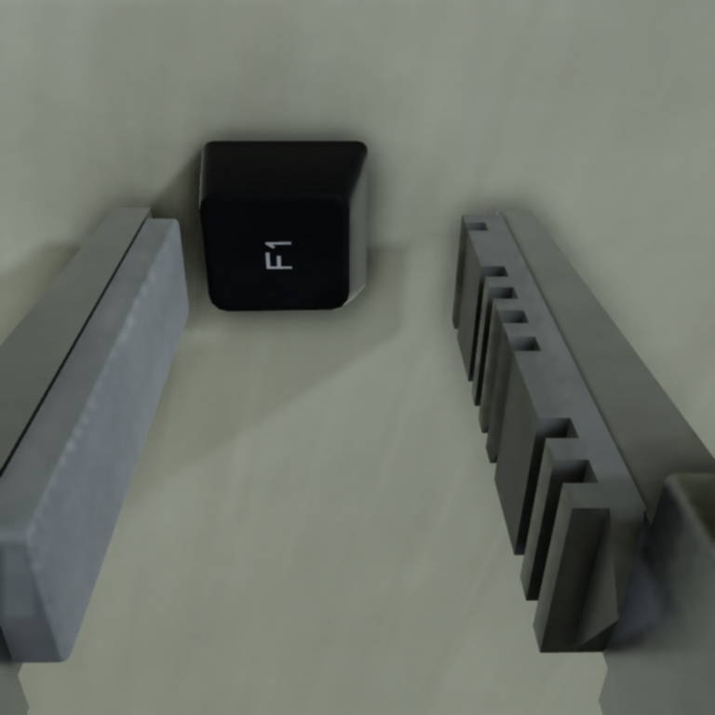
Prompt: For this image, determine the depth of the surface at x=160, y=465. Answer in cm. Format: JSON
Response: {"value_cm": 11}

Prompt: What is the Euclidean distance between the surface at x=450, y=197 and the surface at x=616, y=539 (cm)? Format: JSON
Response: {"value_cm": 6}

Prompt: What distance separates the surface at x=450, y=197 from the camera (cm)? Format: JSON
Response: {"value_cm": 9}

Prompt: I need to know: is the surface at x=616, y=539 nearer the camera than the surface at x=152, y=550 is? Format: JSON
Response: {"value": true}

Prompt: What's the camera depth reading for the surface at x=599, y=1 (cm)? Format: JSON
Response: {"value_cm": 8}

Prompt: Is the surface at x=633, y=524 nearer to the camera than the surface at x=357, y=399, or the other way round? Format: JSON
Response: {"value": "surface at x=633, y=524"}

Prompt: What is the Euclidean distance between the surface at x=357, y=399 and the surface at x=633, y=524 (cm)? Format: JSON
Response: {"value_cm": 6}

